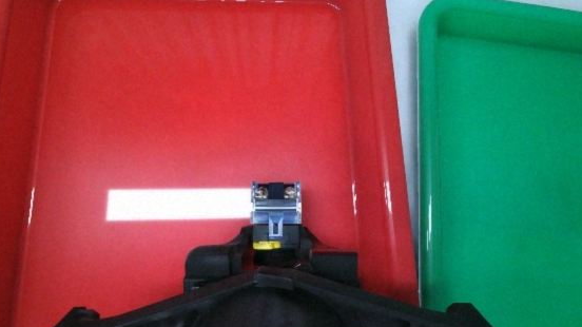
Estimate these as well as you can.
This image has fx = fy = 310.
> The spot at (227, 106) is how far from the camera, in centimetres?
About 21.9 cm from the camera.
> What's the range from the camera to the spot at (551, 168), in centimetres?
About 23.8 cm from the camera.
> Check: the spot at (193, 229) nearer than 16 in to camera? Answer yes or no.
yes
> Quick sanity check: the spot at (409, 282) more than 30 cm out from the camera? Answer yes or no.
no
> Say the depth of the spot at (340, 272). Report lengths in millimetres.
That's 127 mm.
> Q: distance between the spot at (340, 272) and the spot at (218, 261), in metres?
Roughly 0.049 m in a straight line.
